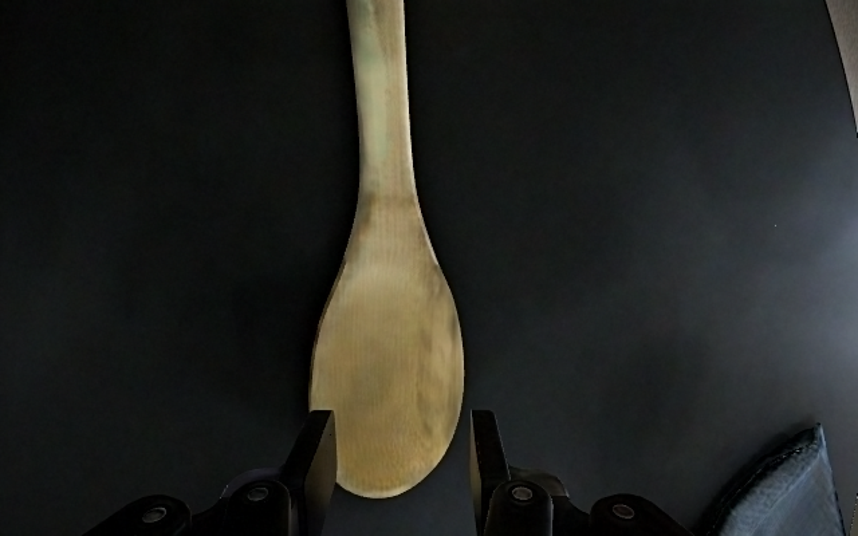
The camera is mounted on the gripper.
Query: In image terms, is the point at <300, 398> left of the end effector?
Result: Yes
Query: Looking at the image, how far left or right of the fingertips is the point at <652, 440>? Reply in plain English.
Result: Roughly 5.2 inches right.
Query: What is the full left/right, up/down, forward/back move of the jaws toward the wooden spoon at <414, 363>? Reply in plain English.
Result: Head 0.1 inches right, 0.1 inches up and 2.1 inches forward.
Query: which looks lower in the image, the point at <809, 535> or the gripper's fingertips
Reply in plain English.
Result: The point at <809, 535> is lower in the image.
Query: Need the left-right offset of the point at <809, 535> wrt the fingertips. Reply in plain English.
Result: It's 11.1 inches right.
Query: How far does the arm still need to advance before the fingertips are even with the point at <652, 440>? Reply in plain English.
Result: 4.9 inches along the approach axis.
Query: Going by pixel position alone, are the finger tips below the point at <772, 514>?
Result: No.
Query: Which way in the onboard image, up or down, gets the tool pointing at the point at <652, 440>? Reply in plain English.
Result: Head down to aim at the point at <652, 440>.
